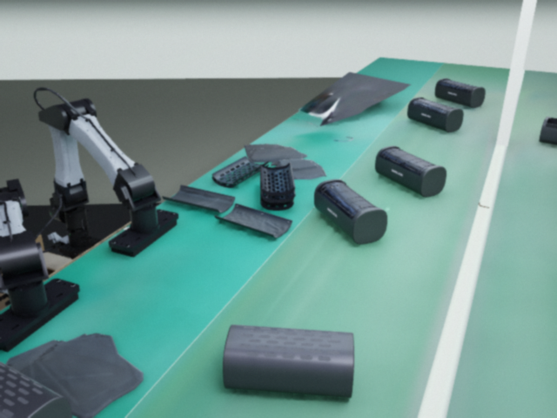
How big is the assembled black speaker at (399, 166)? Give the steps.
Physical size ≈ 22.3 cm
Opposite edges: (376, 156), (443, 186)
Apparent size = √((443 − 376)² + (186 − 156)²) = 73 px
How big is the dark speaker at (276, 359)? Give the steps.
Physical size ≈ 20.2 cm
Opposite edges: (223, 356), (354, 365)
Apparent size = √((354 − 223)² + (365 − 356)²) = 131 px
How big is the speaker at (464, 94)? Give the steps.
Physical size ≈ 22.2 cm
Opposite edges: (435, 87), (483, 99)
Apparent size = √((483 − 435)² + (99 − 87)²) = 49 px
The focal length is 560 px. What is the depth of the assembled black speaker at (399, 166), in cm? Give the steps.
Distance from the camera = focal length × physical size / apparent size = 560 × 22.3 / 73 = 171.1 cm
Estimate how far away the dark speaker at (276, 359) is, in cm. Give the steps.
Distance from the camera = focal length × physical size / apparent size = 560 × 20.2 / 131 = 86.4 cm
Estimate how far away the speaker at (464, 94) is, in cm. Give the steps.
Distance from the camera = focal length × physical size / apparent size = 560 × 22.2 / 49 = 253.7 cm
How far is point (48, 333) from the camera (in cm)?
103.7
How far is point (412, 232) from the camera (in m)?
1.403
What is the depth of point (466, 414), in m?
0.867
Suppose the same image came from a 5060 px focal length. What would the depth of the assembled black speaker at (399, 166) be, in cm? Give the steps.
Distance from the camera = focal length × physical size / apparent size = 5060 × 22.3 / 73 = 1545.7 cm
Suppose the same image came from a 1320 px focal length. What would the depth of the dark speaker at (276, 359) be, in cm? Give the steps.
Distance from the camera = focal length × physical size / apparent size = 1320 × 20.2 / 131 = 203.5 cm
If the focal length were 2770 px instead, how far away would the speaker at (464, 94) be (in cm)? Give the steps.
Distance from the camera = focal length × physical size / apparent size = 2770 × 22.2 / 49 = 1255.0 cm
